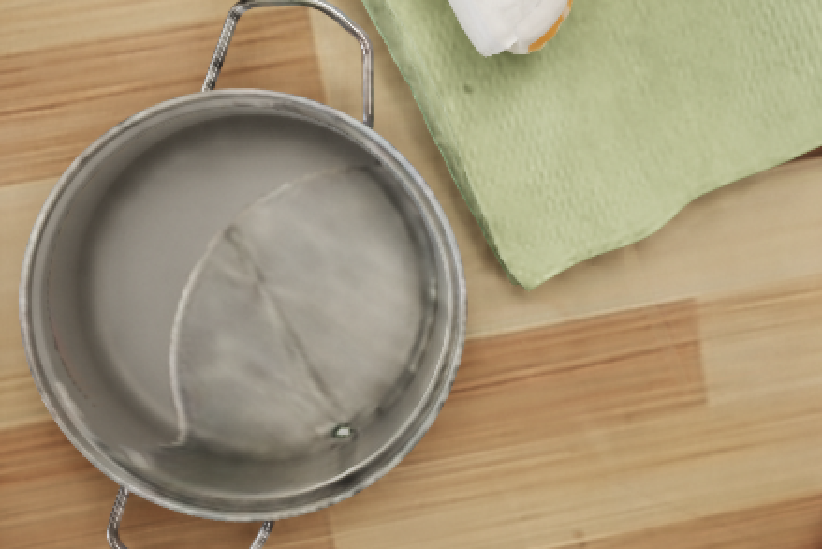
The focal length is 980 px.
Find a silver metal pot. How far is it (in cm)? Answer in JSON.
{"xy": [220, 252], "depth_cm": 24.3}
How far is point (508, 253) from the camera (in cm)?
24.4
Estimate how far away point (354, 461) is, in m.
0.233
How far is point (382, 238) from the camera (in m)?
0.247
